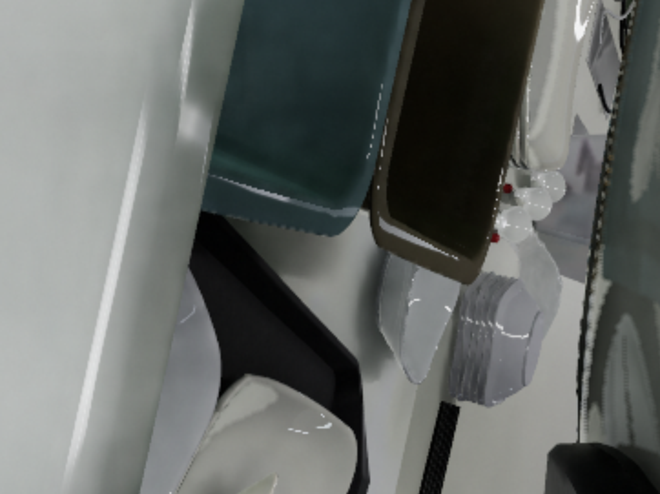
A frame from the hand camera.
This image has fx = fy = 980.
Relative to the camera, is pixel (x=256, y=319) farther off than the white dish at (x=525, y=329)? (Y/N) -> N
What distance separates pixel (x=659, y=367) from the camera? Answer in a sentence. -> The z-distance from the camera to pixel (x=659, y=367) is 10.7cm.
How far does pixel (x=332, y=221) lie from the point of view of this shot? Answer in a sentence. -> Pixel (x=332, y=221) is at a depth of 35.1cm.
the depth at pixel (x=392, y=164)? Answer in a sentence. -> Pixel (x=392, y=164) has a depth from the camera of 60.0cm.
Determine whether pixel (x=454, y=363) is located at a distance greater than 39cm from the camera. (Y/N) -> Y
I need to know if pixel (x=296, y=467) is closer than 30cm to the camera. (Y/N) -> N
